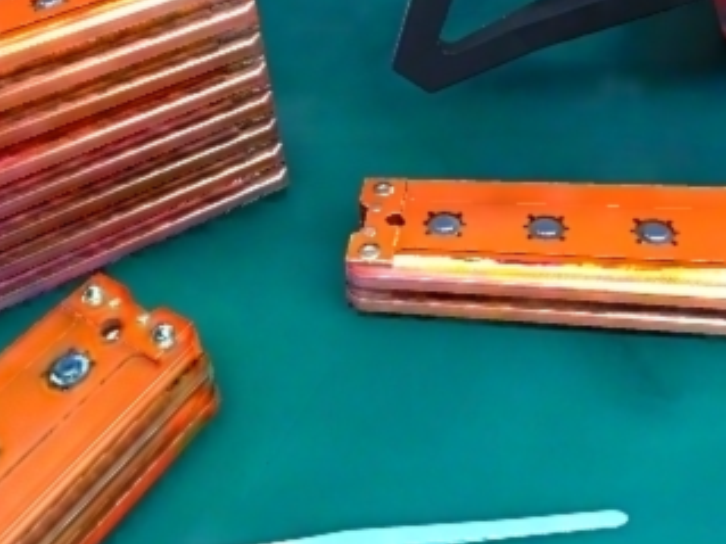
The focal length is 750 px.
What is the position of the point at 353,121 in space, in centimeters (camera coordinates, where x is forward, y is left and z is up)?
(41.8, 0.7, 8.5)

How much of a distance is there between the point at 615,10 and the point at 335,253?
0.641 ft

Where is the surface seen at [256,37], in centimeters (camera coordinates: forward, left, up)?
(31.5, 4.7, 10.2)

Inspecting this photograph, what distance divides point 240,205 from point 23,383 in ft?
0.495

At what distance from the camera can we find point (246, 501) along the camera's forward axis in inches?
10.50

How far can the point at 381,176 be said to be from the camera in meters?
0.382

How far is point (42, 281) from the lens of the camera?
0.335 m

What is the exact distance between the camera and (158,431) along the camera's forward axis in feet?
0.841

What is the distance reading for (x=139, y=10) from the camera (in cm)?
27.8

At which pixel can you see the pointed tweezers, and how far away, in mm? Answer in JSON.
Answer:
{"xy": [358, 542], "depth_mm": 248}

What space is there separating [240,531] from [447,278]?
0.117 m

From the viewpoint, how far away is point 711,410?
0.905 ft

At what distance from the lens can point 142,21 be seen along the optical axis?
11.08 inches

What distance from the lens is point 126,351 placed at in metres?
0.258
